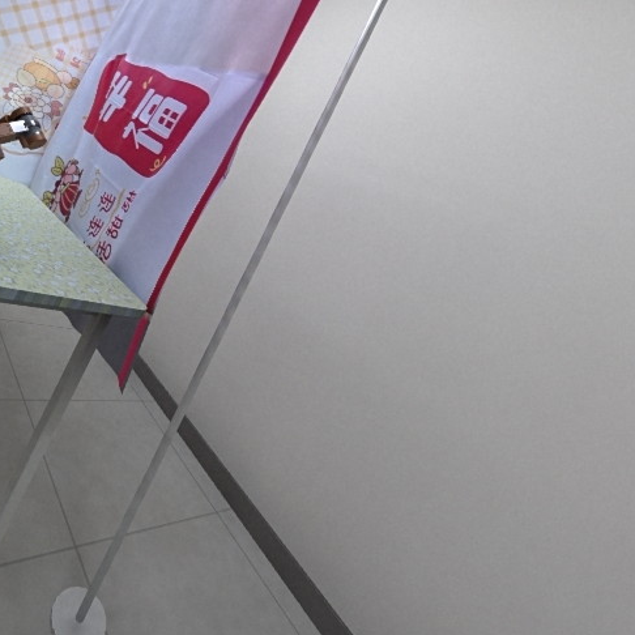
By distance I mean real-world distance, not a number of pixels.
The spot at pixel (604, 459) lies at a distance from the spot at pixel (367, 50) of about 159 cm.
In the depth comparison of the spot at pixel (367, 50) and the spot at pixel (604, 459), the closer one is the spot at pixel (604, 459).
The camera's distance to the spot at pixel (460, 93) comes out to 158 cm.
